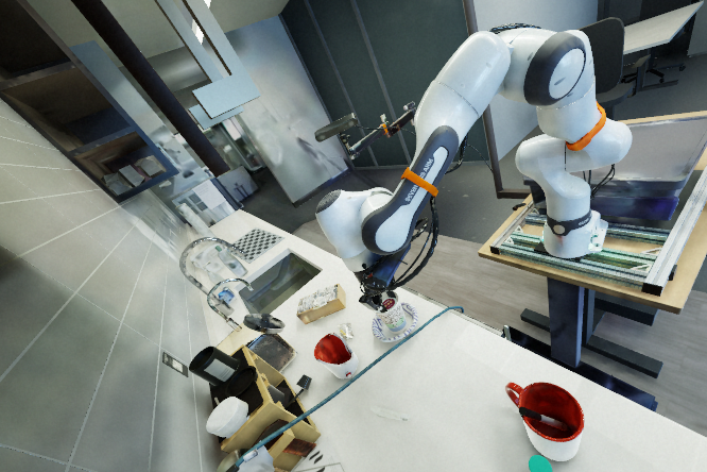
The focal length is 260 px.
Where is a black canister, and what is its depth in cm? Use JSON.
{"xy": [224, 366], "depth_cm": 61.9}
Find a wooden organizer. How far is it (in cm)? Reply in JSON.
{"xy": [261, 408], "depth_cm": 52.5}
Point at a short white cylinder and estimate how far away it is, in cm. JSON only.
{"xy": [225, 417], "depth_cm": 50.2}
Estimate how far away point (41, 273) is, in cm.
51.2
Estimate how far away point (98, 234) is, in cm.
88.1
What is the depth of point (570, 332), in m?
1.083
